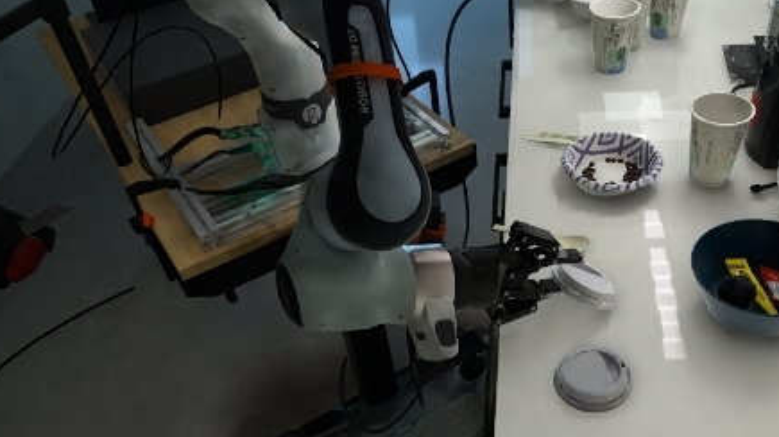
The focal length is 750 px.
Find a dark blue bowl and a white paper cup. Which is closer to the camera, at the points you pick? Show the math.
Dark blue bowl: at (726, 242), depth ≈ 95.9 cm
White paper cup: at (719, 120), depth ≈ 110.7 cm
Compare the depths: 95.9 < 110.7
Answer: dark blue bowl
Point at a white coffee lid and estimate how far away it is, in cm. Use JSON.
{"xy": [593, 289], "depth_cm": 91.1}
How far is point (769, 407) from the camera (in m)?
0.829
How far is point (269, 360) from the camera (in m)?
2.130
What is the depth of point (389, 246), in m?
0.701
